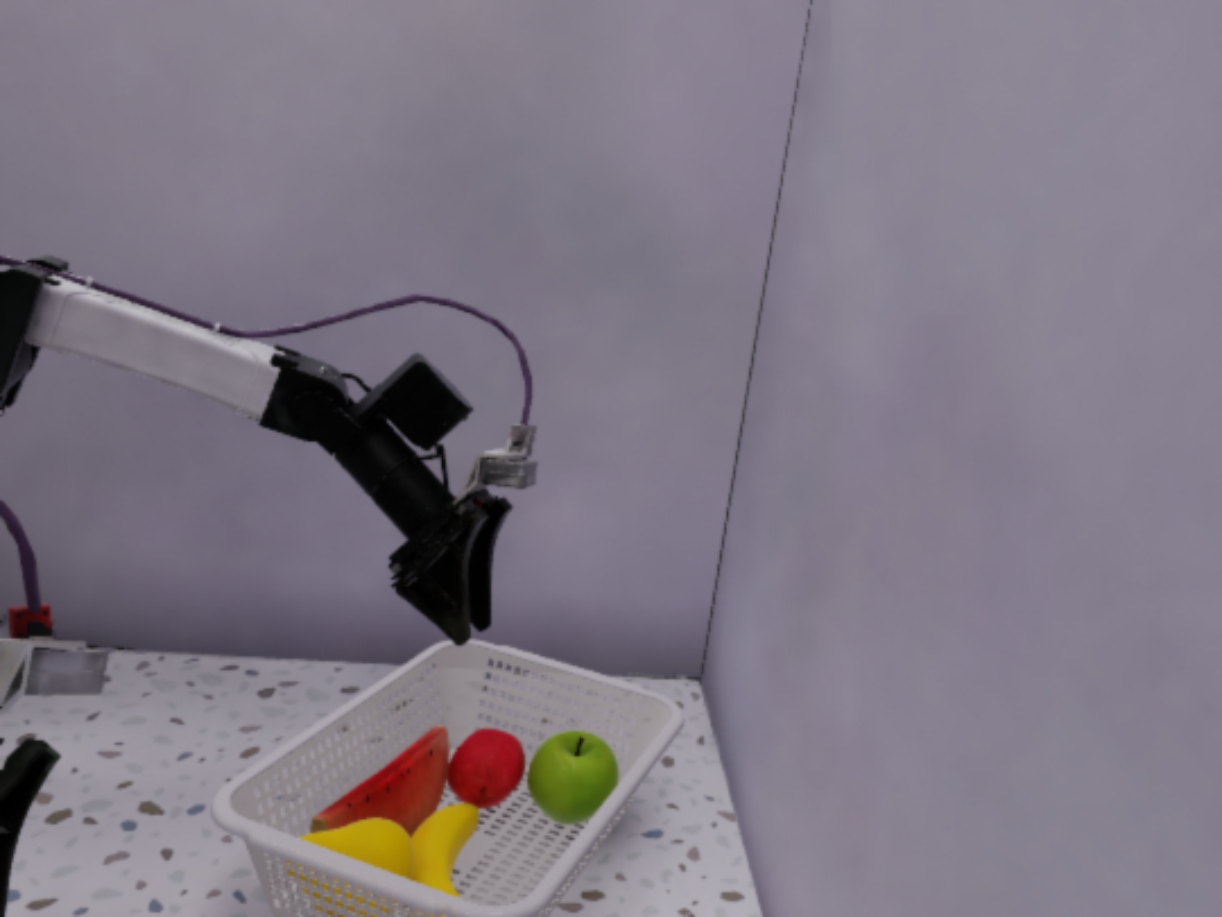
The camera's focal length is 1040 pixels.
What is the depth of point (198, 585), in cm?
117.6
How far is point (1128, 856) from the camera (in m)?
0.39
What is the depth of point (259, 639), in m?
1.21
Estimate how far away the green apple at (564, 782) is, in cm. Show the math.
Physical size ≈ 7.9 cm
Opposite edges: (539, 808), (605, 742)
Apparent size = √((605 − 539)² + (808 − 742)²) = 93 px
Distance = focal length × physical size ÷ apparent size = 1040 × 7.9 ÷ 93 = 88.3 cm
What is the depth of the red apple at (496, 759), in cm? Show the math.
Physical size ≈ 7.0 cm
Opposite edges: (459, 796), (518, 738)
Apparent size = √((518 − 459)² + (796 − 738)²) = 83 px
Distance = focal length × physical size ÷ apparent size = 1040 × 7.0 ÷ 83 = 87.7 cm
